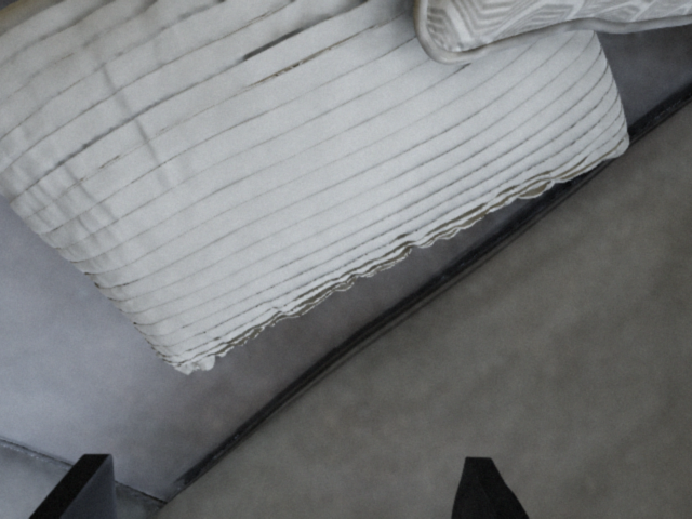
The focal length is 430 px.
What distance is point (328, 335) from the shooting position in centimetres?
48.9

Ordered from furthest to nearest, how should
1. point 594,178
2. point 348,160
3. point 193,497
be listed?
point 193,497 > point 594,178 > point 348,160

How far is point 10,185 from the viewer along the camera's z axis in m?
0.23

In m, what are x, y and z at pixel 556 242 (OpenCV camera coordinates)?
(0.190, -0.015, 0.407)

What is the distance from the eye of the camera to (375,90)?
0.22 meters

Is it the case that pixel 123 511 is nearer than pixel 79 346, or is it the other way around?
pixel 79 346

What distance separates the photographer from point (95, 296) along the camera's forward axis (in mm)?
390

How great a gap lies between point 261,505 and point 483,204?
1.158ft

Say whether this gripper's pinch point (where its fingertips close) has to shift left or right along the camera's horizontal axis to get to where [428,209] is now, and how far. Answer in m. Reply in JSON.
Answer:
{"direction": "right", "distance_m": 0.069}

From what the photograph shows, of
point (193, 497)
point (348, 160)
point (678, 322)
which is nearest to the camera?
point (348, 160)

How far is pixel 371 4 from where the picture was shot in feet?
0.68

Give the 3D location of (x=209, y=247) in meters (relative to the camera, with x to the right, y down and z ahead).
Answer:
(-0.080, -0.007, 0.247)

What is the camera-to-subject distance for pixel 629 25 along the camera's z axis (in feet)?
0.80

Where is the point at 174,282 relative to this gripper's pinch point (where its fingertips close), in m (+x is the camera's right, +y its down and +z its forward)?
(-0.089, -0.043, 0.140)

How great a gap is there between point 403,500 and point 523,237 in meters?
0.27

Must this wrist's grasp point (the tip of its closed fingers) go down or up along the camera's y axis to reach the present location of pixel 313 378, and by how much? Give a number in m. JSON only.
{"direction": "down", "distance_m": 0.080}

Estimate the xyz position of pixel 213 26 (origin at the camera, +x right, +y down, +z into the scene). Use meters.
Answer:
(-0.063, -0.111, 0.203)

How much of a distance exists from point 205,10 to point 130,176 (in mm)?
90

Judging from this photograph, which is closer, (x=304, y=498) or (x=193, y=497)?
(x=304, y=498)

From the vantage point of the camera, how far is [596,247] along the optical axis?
377 millimetres

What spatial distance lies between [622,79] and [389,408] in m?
0.37

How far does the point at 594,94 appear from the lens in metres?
0.29

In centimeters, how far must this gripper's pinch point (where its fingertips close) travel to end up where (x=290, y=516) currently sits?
33.5

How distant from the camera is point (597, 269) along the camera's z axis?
366mm

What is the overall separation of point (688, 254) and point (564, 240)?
89mm

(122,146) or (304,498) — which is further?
(304,498)

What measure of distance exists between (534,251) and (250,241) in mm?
286
